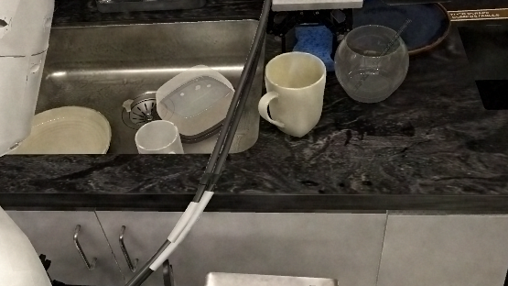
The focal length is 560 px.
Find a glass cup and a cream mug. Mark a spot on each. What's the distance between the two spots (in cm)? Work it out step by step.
Glass cup: at (370, 69), depth ≈ 87.4 cm
Cream mug: at (297, 102), depth ≈ 83.8 cm
Offset across the image ≈ 13.1 cm
Depth offset = 87.4 - 83.8 = 3.6 cm
Straight-line distance = √(offset across the image² + depth offset²) = √(13.1² + 3.6²) = 13.6 cm
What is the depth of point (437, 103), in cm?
92.4
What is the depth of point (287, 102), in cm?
84.1
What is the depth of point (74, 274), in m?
1.07
